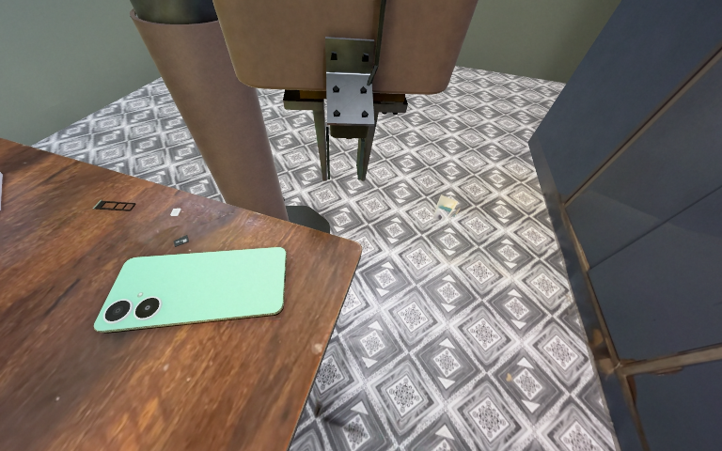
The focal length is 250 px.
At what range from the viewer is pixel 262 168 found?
0.70 metres

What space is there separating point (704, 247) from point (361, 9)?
101.9 centimetres

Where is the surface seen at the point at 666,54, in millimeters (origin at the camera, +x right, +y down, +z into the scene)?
(1029, -576, 859)

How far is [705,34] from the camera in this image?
0.75 metres

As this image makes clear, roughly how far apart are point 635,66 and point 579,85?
326mm

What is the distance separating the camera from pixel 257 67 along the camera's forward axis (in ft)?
0.49

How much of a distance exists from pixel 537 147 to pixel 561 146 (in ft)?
0.82

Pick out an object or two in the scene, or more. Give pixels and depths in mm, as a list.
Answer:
- mint green smartphone [239,281]: 266 mm

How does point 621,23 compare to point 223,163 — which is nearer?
point 223,163

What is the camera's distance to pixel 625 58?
1.03m

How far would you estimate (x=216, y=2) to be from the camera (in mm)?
129

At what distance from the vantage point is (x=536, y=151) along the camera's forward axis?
154.9cm

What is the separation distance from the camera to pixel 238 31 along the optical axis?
0.445 ft

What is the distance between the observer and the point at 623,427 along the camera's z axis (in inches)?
28.86

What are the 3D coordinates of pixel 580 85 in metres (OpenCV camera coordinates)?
(1.098, -0.703, 1.273)

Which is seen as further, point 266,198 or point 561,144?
point 561,144

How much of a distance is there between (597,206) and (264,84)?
51.23 inches

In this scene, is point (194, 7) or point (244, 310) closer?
point (244, 310)
